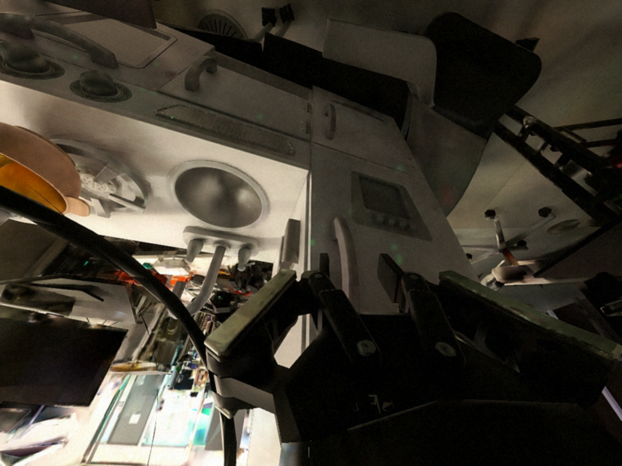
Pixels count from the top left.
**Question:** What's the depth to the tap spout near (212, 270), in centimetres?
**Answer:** Judging by eye, the tap spout near (212, 270) is 39.2 cm from the camera.

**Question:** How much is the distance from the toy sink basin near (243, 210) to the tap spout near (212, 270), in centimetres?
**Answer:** The direct distance between the toy sink basin near (243, 210) and the tap spout near (212, 270) works out to 13.3 cm.

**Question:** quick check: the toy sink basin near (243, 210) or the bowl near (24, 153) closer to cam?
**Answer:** For the toy sink basin near (243, 210) versus the bowl near (24, 153), closer to the camera is the bowl.

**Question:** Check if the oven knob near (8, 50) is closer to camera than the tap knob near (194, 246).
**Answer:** yes

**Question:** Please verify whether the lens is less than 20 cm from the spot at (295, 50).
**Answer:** no

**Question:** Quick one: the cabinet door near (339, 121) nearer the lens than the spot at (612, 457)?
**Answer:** no

